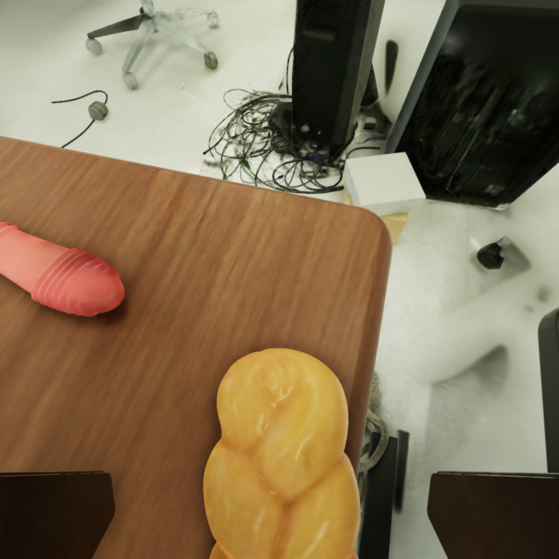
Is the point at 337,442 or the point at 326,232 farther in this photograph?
the point at 326,232

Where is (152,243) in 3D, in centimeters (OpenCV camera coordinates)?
(-5.4, -1.5, 14.2)

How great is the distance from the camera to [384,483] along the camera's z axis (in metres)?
0.726

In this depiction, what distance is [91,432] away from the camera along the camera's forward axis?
107 millimetres

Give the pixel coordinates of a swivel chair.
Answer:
[153,22]

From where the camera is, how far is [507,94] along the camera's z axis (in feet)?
2.557

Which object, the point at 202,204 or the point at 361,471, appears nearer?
the point at 202,204

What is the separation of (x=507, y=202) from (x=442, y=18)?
1.821 ft

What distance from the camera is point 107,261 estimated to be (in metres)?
0.138

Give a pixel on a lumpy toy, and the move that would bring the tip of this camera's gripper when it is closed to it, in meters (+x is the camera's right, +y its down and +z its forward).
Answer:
(278,473), offset (0.002, -0.004, 0.000)

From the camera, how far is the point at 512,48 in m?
0.701

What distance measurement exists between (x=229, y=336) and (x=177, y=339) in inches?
0.75

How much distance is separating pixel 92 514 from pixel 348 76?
3.551 ft

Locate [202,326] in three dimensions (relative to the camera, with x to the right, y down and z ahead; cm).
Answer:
(-2.8, 1.7, 12.4)

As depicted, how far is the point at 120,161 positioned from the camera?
166 mm

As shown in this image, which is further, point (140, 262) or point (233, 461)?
point (140, 262)

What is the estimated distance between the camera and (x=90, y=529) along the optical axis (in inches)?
2.74

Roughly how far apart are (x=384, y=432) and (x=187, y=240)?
77.9 centimetres

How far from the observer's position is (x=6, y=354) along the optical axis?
0.395ft
